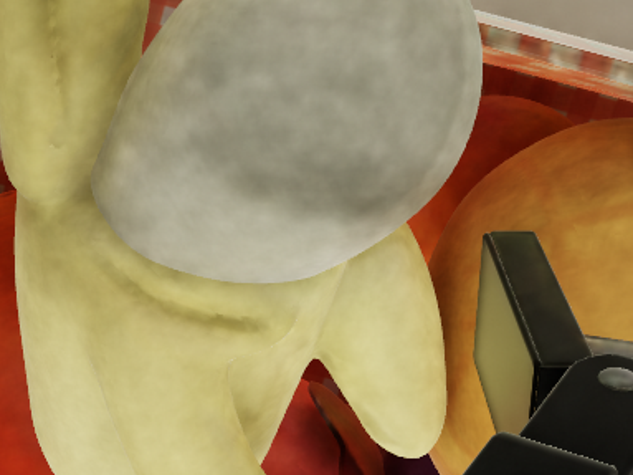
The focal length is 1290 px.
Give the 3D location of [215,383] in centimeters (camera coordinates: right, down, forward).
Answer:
(-1.5, 2.1, 19.0)

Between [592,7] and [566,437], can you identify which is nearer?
[566,437]

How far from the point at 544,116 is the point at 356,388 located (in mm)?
96

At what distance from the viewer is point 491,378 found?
17.5cm

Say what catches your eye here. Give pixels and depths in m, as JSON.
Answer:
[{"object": "banana plush toy", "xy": [275, 88], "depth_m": 0.166}]

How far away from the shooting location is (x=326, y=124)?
0.17 meters

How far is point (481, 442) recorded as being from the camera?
0.23m

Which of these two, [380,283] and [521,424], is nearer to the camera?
[521,424]

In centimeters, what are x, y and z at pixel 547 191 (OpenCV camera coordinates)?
(3.9, -0.8, 22.0)

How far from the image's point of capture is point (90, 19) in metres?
0.18

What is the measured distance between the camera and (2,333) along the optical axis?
0.856ft

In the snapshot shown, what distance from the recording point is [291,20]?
0.17 meters

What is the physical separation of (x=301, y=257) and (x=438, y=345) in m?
0.04

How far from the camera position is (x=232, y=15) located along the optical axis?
0.17 metres

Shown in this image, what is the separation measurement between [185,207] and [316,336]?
0.134 feet

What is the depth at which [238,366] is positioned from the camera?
0.646 feet

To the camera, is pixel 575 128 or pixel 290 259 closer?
pixel 290 259

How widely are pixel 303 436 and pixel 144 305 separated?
119 mm
